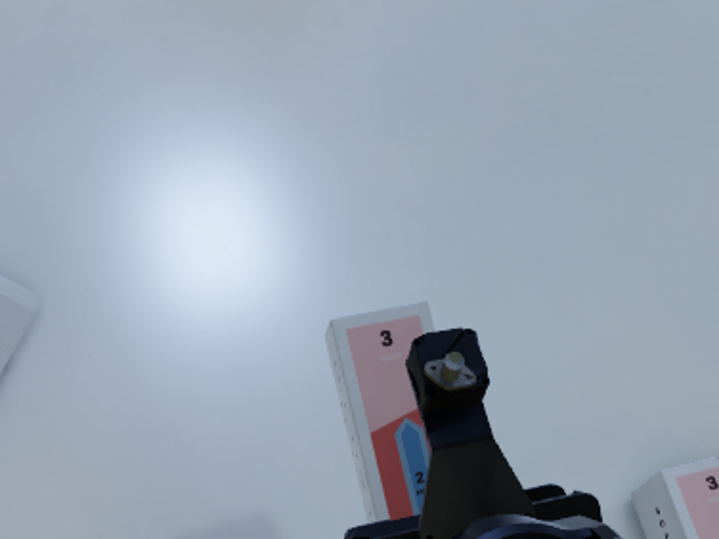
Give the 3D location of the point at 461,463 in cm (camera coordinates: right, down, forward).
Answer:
(4.0, 7.5, 50.4)

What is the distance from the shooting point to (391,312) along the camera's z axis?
2.017ft

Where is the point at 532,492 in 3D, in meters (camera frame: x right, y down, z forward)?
(0.072, 0.092, 0.541)

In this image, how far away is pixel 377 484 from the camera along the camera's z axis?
0.591 meters

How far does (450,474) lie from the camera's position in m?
0.503

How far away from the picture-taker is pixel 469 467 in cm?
50.4

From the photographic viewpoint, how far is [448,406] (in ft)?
1.659

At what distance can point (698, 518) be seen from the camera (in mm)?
683

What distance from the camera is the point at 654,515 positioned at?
2.296ft

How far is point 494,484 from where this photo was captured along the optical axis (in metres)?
0.505

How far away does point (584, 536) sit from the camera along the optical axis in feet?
1.518
